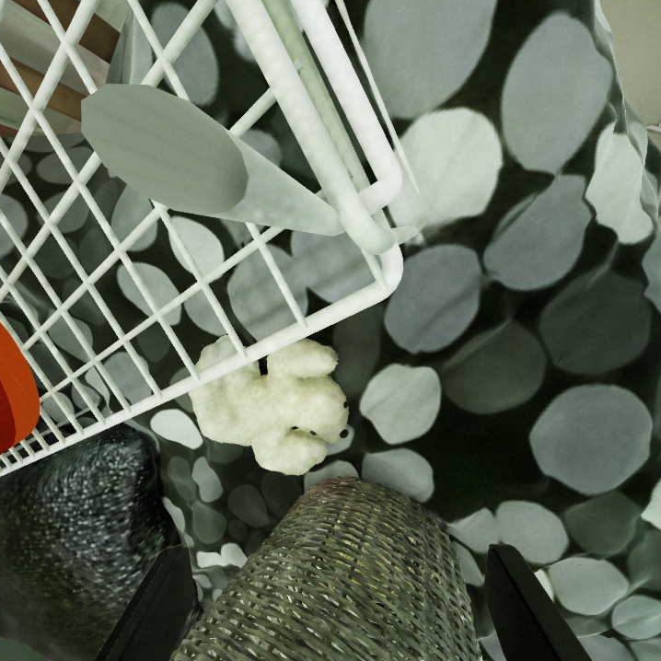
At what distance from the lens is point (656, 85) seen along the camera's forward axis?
1.949 ft

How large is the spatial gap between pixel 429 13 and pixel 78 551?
689 mm

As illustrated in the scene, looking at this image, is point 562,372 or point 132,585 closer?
point 562,372

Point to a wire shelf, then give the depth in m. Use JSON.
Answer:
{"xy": [133, 121], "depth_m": 0.012}

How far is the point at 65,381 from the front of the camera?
0.127m

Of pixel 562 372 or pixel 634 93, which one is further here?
pixel 634 93

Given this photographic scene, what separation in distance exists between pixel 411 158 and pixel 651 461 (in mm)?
302

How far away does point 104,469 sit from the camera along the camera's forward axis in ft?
1.110

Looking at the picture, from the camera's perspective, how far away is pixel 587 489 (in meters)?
0.192

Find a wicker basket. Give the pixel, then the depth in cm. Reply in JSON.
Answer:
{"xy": [405, 523], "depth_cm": 23.1}

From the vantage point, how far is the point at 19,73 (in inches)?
10.25

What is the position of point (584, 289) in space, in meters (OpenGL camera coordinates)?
(0.192, 0.032, -0.177)

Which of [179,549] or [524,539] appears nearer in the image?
[179,549]

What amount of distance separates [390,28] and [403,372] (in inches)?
10.39

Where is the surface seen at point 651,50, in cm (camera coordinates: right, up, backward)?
(83.6, 73.1, -58.2)

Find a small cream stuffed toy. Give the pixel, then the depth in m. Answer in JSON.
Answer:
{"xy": [304, 397], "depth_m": 0.223}

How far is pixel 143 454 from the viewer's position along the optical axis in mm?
361

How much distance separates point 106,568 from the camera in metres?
0.347

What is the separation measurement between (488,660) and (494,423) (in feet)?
0.898

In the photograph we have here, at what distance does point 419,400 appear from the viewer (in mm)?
221
